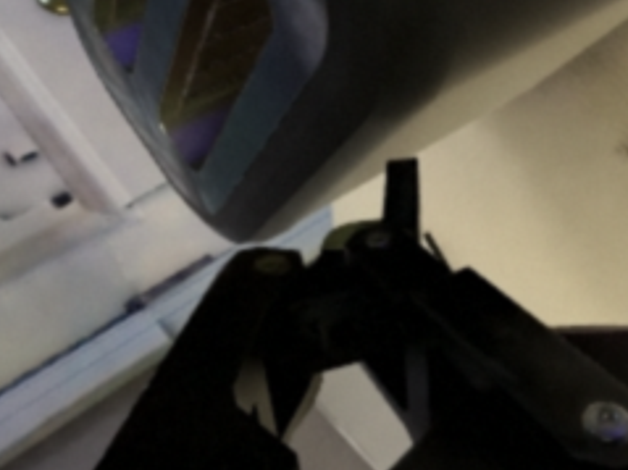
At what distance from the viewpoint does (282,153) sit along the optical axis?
0.209 meters

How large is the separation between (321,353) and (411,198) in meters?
0.037

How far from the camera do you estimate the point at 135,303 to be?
2.362ft

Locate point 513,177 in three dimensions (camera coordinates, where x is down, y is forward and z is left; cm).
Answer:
(-3.7, 42.0, -12.8)

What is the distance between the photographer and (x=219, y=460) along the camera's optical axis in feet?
0.268

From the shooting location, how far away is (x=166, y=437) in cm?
8.6

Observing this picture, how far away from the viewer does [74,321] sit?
0.716m

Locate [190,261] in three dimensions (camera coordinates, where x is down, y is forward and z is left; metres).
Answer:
(0.026, 0.758, 0.124)

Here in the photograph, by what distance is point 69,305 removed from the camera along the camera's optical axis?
72.2 centimetres

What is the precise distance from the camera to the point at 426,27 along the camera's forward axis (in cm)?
14.2

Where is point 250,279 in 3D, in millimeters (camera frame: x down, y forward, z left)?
(7, 115, 9)

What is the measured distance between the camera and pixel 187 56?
244 millimetres

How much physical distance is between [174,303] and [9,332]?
0.478ft

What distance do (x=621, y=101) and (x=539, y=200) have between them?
103 millimetres

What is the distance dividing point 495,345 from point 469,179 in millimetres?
389

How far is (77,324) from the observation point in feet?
2.347
